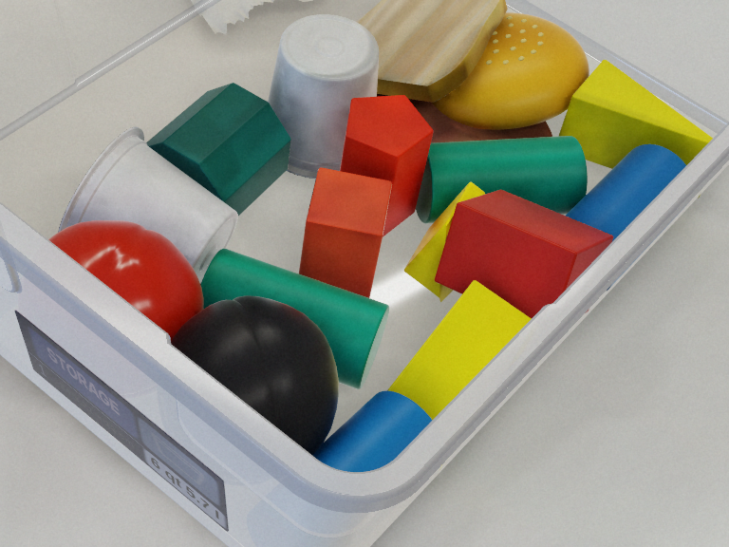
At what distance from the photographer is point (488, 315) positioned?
17.12 inches

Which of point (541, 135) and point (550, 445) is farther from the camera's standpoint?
point (541, 135)

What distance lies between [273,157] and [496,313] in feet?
0.330

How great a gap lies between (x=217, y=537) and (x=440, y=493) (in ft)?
0.243

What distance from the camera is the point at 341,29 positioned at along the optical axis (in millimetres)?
492

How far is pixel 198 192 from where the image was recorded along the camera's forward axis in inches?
17.36

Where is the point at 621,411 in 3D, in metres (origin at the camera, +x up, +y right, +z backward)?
(-0.048, 0.089, -0.458)

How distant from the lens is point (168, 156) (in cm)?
45.4

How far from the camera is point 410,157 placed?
1.516 ft

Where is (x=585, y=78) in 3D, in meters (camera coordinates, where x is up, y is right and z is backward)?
(0.077, 0.088, -0.523)

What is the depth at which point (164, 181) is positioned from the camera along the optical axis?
0.436 metres

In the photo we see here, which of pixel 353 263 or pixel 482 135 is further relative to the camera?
pixel 482 135

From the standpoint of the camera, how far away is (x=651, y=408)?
46.1 cm

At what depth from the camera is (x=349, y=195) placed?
1.460 ft

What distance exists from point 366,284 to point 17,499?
0.136m

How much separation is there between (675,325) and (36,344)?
9.14 inches

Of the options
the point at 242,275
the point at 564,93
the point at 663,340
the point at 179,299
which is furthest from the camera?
the point at 564,93
